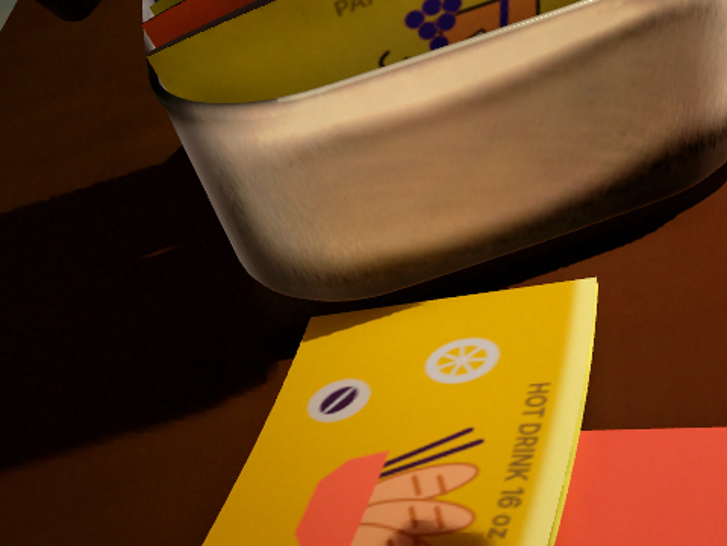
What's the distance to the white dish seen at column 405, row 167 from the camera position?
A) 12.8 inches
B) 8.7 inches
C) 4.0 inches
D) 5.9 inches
B) 8.7 inches
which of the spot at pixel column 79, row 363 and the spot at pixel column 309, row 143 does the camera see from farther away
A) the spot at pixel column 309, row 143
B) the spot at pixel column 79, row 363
B) the spot at pixel column 79, row 363
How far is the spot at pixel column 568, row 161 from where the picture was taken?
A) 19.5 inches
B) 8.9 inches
B) 8.9 inches
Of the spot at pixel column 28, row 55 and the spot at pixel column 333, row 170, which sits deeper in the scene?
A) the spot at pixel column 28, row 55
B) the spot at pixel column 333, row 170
A) the spot at pixel column 28, row 55
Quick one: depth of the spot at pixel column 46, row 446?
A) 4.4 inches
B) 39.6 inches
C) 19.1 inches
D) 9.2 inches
D) 9.2 inches
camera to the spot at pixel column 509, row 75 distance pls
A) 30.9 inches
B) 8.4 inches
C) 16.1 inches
B) 8.4 inches
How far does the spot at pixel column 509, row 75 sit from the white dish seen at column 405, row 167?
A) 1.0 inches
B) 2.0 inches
A) 1.0 inches
